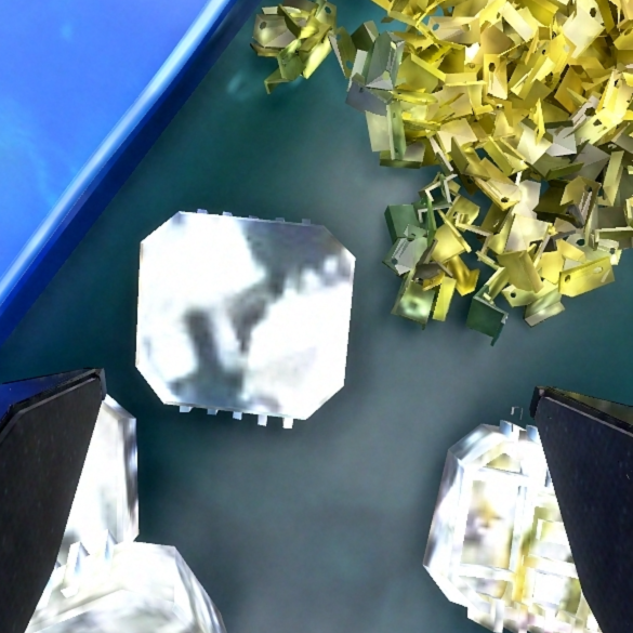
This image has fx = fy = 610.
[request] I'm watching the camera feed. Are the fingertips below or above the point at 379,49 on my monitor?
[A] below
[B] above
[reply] [A] below
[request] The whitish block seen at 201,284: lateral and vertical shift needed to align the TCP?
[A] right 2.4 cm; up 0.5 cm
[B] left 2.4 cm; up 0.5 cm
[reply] [B] left 2.4 cm; up 0.5 cm
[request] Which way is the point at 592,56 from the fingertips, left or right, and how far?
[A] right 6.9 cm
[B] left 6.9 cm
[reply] [A] right 6.9 cm
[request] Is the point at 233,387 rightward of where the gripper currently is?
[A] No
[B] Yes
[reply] [A] No
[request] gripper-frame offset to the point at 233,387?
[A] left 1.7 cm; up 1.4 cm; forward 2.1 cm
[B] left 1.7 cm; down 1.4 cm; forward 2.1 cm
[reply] [B] left 1.7 cm; down 1.4 cm; forward 2.1 cm
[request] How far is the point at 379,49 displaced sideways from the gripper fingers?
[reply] Right 1.4 cm
